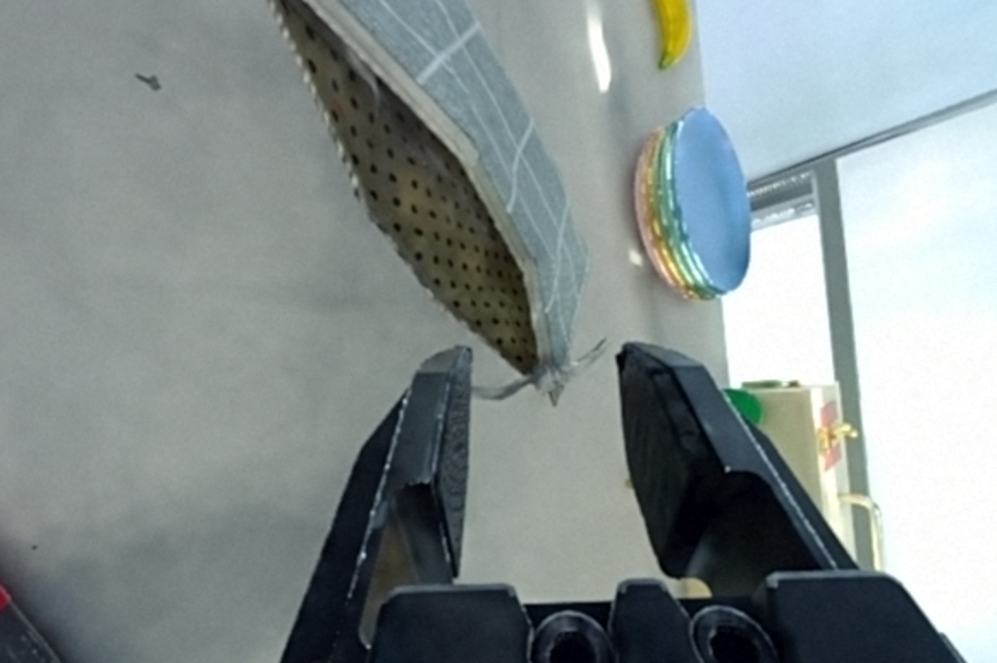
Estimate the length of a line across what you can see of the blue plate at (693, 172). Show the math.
Physical span: about 19.2 cm
Edges: (694, 106), (726, 293)
Span in the image = sqrt((726 - 694)^2 + (293 - 106)^2) = 190 px
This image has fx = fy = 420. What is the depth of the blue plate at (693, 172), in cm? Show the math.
Depth = focal length * physical span / span in the image = 420 * 19.2 / 190 = 42.4 cm
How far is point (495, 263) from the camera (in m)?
0.20
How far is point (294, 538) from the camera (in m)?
0.21
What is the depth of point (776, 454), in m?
0.07
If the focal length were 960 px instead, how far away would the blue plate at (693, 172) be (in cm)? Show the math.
Depth = focal length * physical span / span in the image = 960 * 19.2 / 190 = 97.0 cm
